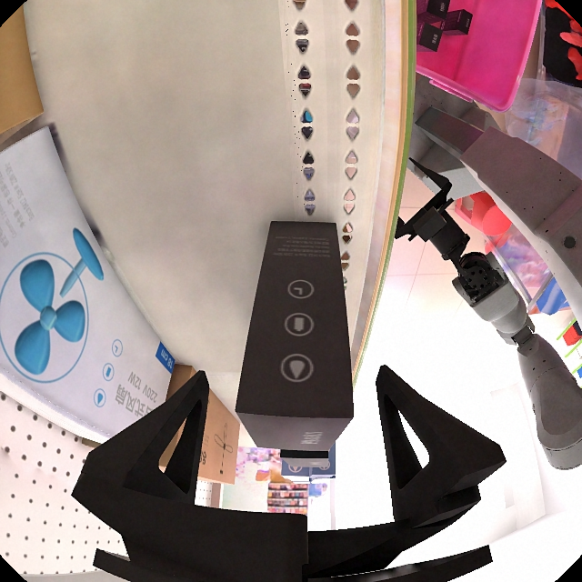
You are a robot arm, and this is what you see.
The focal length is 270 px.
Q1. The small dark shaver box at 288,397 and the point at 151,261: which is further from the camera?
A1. The point at 151,261.

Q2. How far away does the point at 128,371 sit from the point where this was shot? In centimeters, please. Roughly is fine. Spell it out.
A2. Twenty-two centimetres.

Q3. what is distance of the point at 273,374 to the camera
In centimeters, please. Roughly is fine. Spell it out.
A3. Ten centimetres.

